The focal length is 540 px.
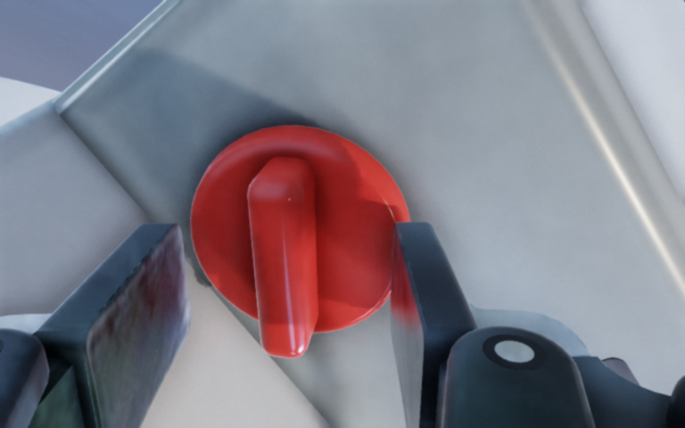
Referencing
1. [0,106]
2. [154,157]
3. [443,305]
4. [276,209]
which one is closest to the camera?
[443,305]

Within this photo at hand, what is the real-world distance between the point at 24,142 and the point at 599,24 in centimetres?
10.8

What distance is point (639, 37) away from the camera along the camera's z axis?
0.308 ft

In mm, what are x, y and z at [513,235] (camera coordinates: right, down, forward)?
(32, 4, 101)

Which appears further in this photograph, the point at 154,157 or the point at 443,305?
the point at 154,157

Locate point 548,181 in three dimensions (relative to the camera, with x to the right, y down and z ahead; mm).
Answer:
(37, -6, 95)

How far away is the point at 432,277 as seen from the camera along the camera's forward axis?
0.071 metres

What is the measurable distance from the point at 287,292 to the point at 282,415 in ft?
0.152

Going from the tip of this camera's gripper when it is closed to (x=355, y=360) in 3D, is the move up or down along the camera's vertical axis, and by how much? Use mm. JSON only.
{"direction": "down", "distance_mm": 23}

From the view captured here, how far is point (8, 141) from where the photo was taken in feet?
0.325

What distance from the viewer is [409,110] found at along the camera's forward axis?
0.308 ft

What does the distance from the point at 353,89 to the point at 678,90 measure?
5.8 cm

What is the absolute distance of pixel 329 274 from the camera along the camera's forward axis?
0.335 feet

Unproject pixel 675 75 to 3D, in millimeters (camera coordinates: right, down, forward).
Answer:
(59, -25, 95)

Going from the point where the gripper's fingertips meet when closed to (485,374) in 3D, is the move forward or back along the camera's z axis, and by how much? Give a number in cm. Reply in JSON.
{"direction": "back", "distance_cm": 5.1}

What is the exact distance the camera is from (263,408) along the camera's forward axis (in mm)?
121

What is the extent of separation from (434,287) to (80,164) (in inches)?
3.04

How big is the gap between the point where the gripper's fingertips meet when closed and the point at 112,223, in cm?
3.9

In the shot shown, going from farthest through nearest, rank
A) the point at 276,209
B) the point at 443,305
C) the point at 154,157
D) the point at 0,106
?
the point at 0,106
the point at 154,157
the point at 276,209
the point at 443,305

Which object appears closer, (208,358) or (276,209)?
(276,209)

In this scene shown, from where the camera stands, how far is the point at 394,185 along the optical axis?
0.319 ft

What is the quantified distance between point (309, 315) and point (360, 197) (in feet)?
0.078

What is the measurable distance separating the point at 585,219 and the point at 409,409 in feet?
0.165

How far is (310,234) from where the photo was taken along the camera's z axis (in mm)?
94

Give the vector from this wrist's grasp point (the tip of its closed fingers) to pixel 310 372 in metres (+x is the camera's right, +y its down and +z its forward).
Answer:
(0.002, 0.027, 0.027)

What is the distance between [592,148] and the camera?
0.091 metres
